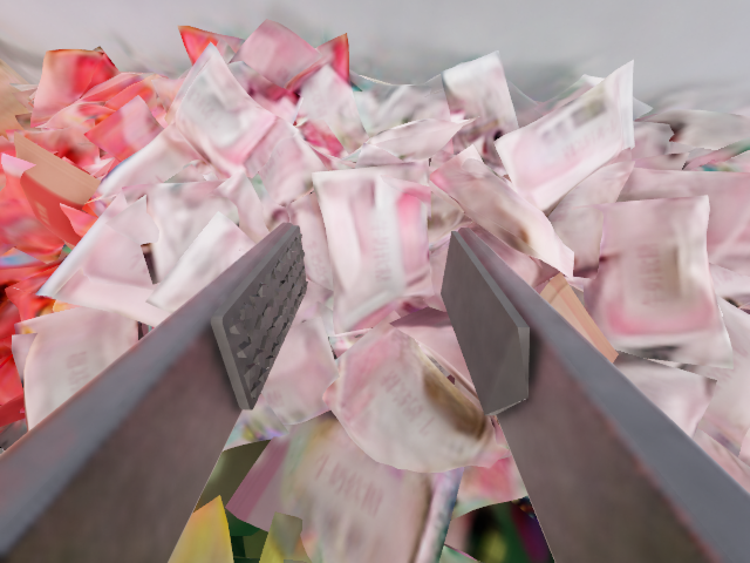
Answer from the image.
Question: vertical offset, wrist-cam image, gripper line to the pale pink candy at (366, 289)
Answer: Down 1.5 cm.

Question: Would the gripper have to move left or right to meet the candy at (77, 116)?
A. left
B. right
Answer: A

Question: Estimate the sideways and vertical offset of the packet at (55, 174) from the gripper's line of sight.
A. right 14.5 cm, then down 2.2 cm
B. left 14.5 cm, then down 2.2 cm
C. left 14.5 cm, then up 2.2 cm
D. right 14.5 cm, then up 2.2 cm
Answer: C

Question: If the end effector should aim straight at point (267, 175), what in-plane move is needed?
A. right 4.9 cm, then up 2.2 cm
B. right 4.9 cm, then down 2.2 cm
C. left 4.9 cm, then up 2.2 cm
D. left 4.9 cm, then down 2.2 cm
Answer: C

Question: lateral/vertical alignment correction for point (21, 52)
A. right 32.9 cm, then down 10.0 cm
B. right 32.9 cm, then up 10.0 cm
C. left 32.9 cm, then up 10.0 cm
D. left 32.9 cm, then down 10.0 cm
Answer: C

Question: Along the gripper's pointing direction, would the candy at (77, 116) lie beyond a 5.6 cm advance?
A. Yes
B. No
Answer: A

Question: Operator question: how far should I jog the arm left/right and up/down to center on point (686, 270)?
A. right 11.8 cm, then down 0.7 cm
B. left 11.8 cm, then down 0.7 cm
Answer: A

